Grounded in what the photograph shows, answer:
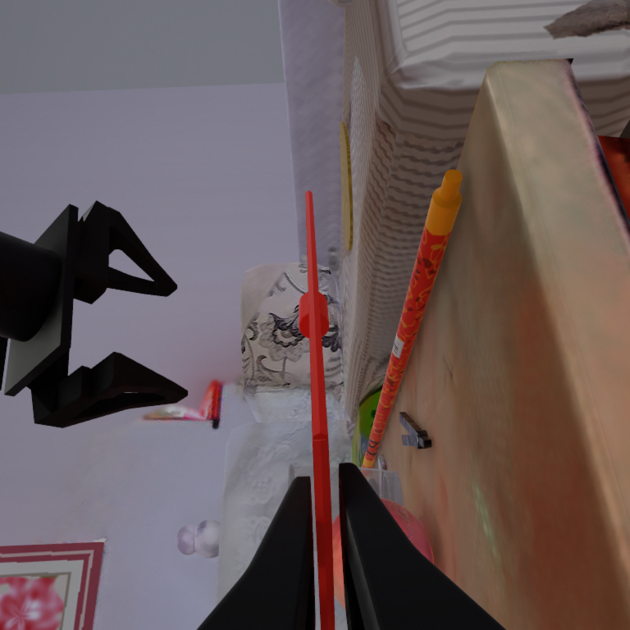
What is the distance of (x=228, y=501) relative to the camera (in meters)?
1.876

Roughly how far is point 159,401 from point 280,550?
11.90 inches

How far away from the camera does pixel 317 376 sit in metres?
0.101

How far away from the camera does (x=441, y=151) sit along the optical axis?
749mm

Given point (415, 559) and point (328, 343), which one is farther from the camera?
point (328, 343)

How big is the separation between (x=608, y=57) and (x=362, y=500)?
0.760 meters

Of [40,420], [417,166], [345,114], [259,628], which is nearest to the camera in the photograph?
[259,628]

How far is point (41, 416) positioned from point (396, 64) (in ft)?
1.978

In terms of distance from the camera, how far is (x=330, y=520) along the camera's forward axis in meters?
0.086

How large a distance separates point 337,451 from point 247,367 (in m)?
0.471

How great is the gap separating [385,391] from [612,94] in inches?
20.52

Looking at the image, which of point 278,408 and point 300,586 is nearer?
point 300,586

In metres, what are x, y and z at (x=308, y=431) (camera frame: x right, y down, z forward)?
(-0.022, 0.418, 1.964)

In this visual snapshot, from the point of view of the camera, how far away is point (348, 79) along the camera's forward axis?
4.052 feet

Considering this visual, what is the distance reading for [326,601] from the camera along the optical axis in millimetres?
94

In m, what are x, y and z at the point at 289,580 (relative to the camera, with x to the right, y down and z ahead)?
(-0.003, 0.034, 0.070)

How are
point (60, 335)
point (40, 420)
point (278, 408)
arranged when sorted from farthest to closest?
1. point (278, 408)
2. point (40, 420)
3. point (60, 335)

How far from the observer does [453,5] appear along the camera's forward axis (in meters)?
0.683

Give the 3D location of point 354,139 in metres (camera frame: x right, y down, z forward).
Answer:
(0.084, -0.369, 1.147)

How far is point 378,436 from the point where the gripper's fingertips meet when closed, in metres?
0.487

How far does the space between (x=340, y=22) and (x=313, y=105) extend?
264 millimetres

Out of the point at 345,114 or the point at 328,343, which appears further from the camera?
the point at 328,343

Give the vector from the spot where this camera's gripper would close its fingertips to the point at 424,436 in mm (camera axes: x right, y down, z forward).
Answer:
(67, 41, 233)

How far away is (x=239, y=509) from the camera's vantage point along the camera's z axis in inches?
72.75

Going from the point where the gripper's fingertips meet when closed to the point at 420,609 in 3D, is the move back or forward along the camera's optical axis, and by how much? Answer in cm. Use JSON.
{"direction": "back", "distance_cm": 5.1}

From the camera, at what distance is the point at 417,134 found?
73.5 cm

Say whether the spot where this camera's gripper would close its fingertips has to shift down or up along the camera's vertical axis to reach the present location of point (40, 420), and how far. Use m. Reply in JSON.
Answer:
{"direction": "down", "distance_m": 0.026}
